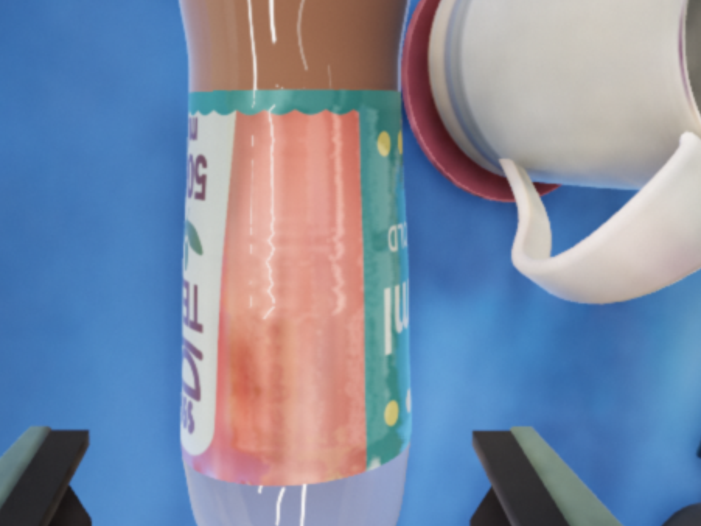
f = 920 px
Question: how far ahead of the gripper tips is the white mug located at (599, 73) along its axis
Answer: Still 0.045 m.

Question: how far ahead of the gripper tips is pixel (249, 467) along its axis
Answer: Still 0.035 m.

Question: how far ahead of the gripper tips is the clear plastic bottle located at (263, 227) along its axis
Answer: Still 0.039 m.

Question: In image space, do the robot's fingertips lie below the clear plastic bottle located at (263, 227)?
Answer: Yes.

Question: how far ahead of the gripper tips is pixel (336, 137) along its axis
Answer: Still 0.042 m.

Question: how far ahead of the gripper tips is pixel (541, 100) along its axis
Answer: Still 0.067 m.

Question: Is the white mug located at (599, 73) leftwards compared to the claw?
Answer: No

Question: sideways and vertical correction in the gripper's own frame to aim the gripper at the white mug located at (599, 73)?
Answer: It's 0.080 m right and 0.079 m up.

